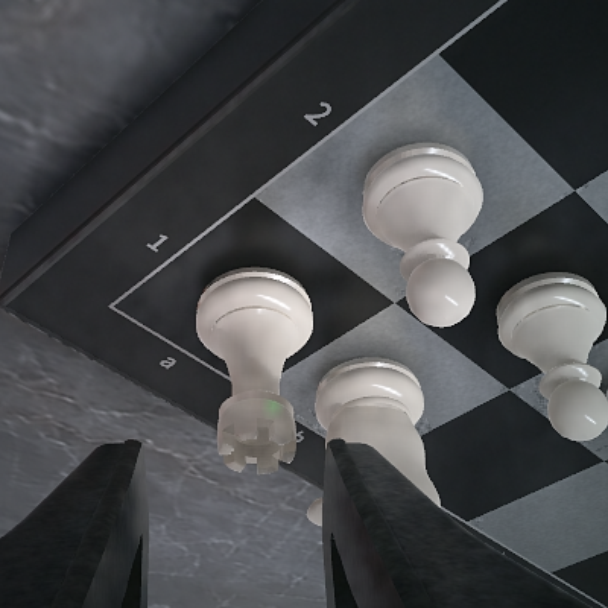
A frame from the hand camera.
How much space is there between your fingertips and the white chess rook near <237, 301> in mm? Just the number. 29
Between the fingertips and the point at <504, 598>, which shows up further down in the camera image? the point at <504, 598>
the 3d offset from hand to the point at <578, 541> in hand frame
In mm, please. right by 75, down by 57 and forward by 56
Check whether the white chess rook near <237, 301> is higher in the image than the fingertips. yes
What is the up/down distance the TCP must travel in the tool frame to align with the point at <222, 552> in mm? down by 87
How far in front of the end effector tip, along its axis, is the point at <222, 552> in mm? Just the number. 86
